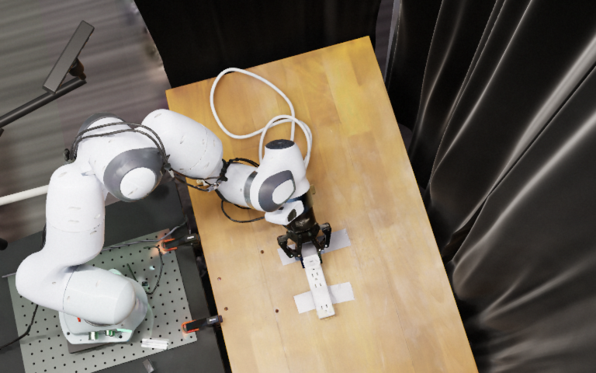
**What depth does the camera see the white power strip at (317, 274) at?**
1.93 m

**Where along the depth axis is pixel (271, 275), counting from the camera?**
1.96 m

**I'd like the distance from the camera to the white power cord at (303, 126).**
2.03 m

